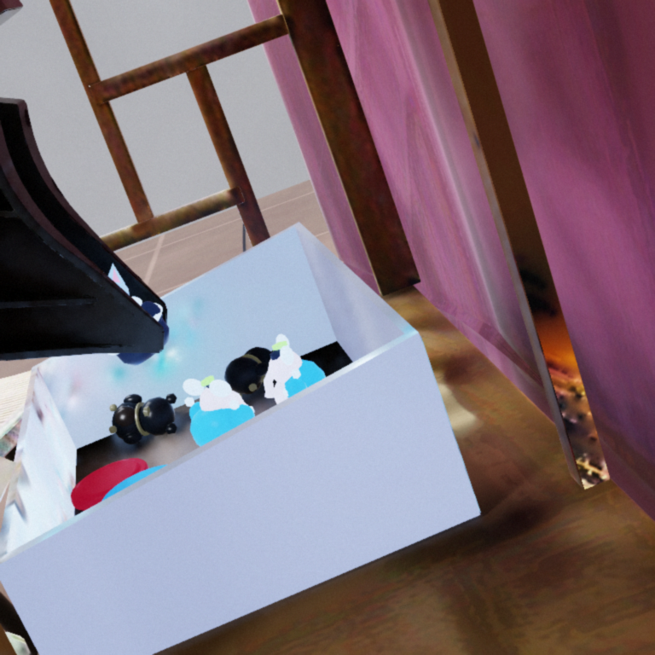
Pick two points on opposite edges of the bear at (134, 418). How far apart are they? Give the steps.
True size ≈ 3.7 cm
Opposite edges: (112, 419), (174, 418)
Apparent size = √((174 − 112)² + (419 − 418)²) = 62 px
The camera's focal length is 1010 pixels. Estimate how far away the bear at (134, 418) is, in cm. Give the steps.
Distance from the camera = focal length × true size / apparent size = 1010 × 3.7 / 62 = 60.3 cm
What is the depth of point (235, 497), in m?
0.388
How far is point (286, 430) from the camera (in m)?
0.385
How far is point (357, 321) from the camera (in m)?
0.517
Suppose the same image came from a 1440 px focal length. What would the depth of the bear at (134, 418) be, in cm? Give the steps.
Distance from the camera = focal length × true size / apparent size = 1440 × 3.7 / 62 = 85.9 cm
